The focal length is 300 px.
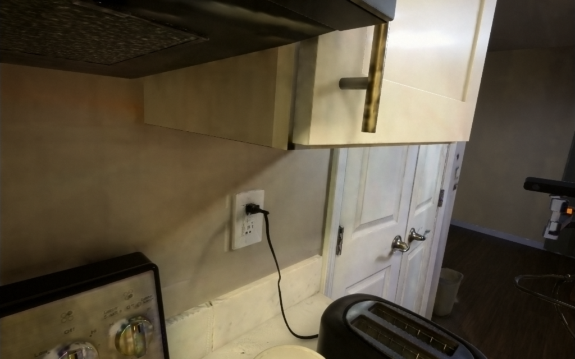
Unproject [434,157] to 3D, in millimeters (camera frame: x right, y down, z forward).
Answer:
(673, -101, 1375)

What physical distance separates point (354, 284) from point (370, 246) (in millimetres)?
149

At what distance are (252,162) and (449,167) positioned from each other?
1293 mm

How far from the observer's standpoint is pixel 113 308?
38.4cm

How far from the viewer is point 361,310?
0.50m

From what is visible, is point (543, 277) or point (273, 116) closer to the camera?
point (273, 116)

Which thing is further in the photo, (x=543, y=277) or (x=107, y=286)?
(x=543, y=277)

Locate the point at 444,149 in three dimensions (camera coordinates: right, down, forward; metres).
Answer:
(0.767, -0.147, 1.471)

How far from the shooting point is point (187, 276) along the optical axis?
580 mm

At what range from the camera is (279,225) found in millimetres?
738

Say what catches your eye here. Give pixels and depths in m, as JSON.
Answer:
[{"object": "wall outlet", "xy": [242, 222], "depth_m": 0.640}, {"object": "closet door", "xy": [423, 176], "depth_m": 1.296}, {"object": "toaster power cord", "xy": [267, 230], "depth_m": 0.602}]

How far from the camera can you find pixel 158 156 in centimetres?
49.4

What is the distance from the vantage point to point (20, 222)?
38.6 centimetres

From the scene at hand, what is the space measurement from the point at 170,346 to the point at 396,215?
913 millimetres

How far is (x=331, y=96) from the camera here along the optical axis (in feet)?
0.81

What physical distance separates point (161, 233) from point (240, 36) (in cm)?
41.8

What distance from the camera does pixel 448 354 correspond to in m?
0.45

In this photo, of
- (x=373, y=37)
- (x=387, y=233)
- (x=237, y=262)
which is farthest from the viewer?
(x=387, y=233)
